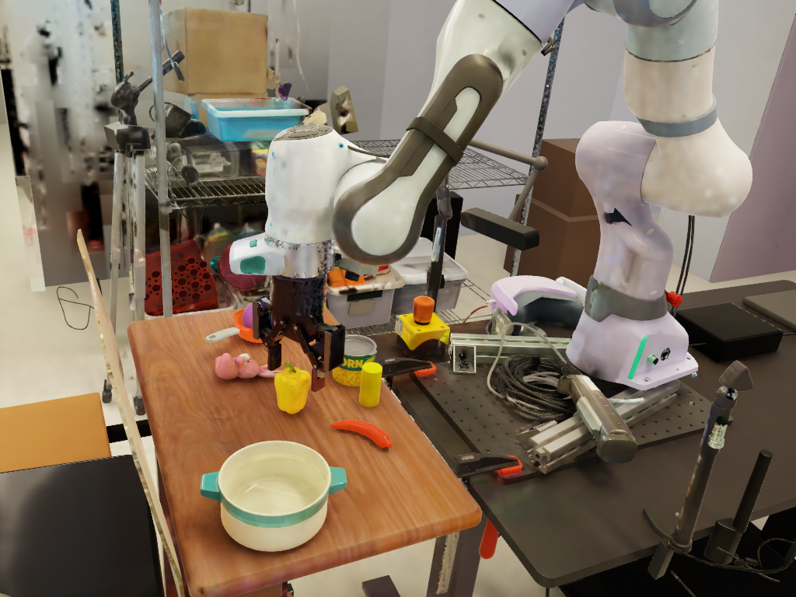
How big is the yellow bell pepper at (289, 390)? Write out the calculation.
Actual size ≈ 6.3 cm
Edges: (285, 411), (295, 367)
Size in pixels = √((295 - 285)² + (411 - 367)²) = 45 px
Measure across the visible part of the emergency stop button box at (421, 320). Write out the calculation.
Actual size ≈ 11.1 cm
Edges: (418, 297), (426, 357)
Size in pixels = √((426 - 418)² + (357 - 297)²) = 61 px
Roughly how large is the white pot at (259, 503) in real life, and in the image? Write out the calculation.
Actual size ≈ 13.2 cm
Edges: (225, 529), (324, 459)
Size in pixels = √((324 - 225)² + (529 - 459)²) = 121 px
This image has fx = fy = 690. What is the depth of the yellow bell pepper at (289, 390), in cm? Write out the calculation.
Depth = focal length × actual size / size in pixels = 690 × 6.3 / 45 = 96.6 cm
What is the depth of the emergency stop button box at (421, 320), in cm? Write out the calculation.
Depth = focal length × actual size / size in pixels = 690 × 11.1 / 61 = 125.6 cm
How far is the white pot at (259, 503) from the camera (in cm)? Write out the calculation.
Depth = focal length × actual size / size in pixels = 690 × 13.2 / 121 = 75.3 cm
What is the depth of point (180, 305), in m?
2.296
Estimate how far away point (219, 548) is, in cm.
75.1
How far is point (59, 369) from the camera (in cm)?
234.7
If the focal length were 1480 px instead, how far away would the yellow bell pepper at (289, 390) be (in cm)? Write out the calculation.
Depth = focal length × actual size / size in pixels = 1480 × 6.3 / 45 = 207.2 cm
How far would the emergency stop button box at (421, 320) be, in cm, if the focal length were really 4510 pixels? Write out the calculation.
Depth = focal length × actual size / size in pixels = 4510 × 11.1 / 61 = 820.7 cm
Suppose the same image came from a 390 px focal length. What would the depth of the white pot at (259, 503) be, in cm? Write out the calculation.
Depth = focal length × actual size / size in pixels = 390 × 13.2 / 121 = 42.5 cm
